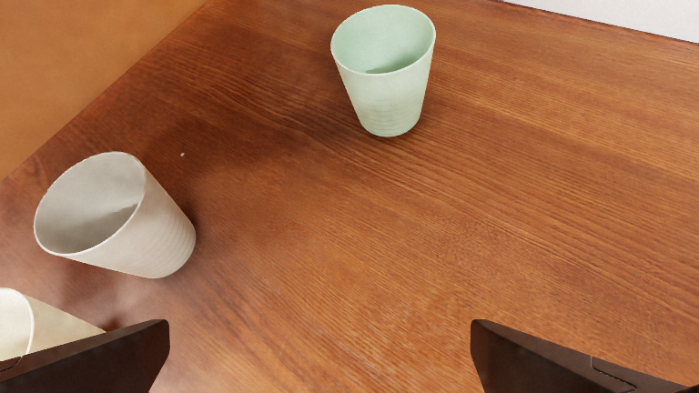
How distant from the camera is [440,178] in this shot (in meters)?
0.30

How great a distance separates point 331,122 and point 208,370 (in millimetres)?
227

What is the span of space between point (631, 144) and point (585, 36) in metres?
0.13

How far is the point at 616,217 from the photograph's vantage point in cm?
26.2

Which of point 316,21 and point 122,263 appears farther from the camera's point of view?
point 316,21

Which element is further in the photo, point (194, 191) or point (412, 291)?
point (194, 191)

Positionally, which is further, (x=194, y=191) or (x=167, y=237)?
(x=194, y=191)

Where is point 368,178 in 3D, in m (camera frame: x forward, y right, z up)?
(0.311, 0.016, 0.015)

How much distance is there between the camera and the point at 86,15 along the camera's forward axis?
1.256 ft

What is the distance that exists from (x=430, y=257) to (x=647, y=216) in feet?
0.50

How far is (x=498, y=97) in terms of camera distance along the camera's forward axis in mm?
331

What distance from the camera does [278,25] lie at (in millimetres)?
435

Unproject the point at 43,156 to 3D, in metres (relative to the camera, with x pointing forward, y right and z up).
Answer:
(0.390, -0.324, 0.043)

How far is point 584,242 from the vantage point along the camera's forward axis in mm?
257

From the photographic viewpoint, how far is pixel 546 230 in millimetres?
266

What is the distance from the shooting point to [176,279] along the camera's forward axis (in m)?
0.29

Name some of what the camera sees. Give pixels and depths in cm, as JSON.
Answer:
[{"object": "green cup", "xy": [382, 91], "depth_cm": 26.5}, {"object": "grey cup", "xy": [81, 221], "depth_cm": 26.7}]

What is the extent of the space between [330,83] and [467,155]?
0.516 feet
